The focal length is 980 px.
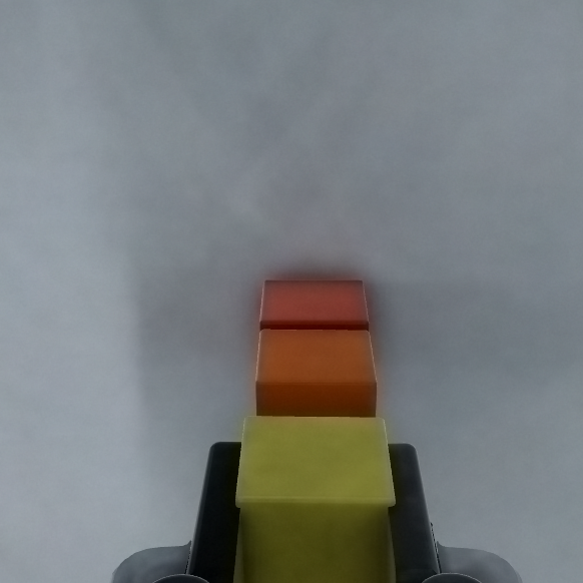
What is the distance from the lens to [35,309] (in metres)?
0.257

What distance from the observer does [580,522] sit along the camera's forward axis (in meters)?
0.281

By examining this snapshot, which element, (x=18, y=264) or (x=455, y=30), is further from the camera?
(x=18, y=264)

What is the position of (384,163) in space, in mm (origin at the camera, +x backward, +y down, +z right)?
(-240, -32, 23)

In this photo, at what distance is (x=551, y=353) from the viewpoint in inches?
10.24

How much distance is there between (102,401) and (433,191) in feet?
0.344

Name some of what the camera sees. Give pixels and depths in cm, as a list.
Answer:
- red cube (299,311): 23.4 cm
- yellow cube (309,472): 16.4 cm

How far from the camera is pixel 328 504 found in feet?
0.517

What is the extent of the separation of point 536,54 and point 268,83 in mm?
64

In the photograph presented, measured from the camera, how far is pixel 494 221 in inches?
9.67

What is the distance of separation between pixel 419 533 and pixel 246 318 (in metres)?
0.114

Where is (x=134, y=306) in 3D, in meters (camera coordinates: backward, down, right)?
(-0.256, 0.004, -0.041)

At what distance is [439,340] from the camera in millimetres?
259

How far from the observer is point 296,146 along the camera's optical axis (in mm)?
238

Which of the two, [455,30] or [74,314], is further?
[74,314]

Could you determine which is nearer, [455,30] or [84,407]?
[455,30]

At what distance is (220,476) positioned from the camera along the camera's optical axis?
0.544 feet
